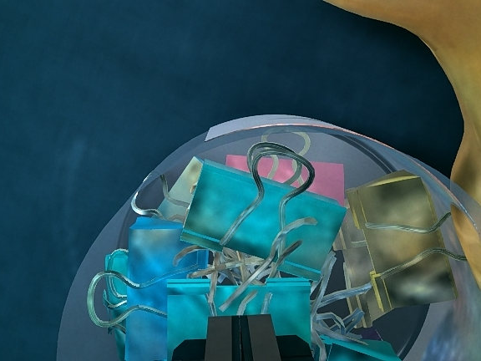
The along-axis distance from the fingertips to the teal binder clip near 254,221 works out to 1 centimeter.
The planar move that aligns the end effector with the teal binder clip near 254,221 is 0 centimeters to the right and 3 centimeters up.
